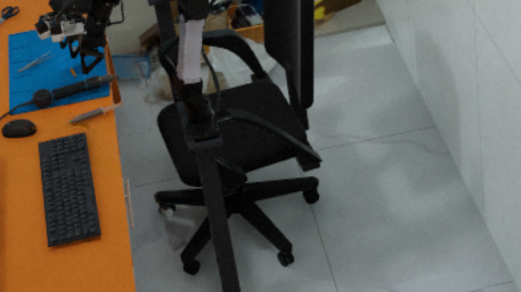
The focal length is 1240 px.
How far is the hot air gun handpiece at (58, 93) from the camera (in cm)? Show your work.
Real size ~ 26.3 cm
Opposite edges: (23, 102), (111, 81)
Apparent size = sqrt((111 - 23)**2 + (102 - 81)**2) = 90 px
Depth = focal length * real size / apparent size = 1240 * 26.3 / 90 = 362.4 cm
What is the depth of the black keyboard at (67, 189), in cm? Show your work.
Real size ~ 13.8 cm
Opposite edges: (42, 193), (94, 185)
Apparent size = sqrt((94 - 42)**2 + (193 - 185)**2) = 53 px
Depth = focal length * real size / apparent size = 1240 * 13.8 / 53 = 322.9 cm
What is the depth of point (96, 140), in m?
3.454
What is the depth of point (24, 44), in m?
3.943
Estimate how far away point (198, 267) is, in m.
3.951
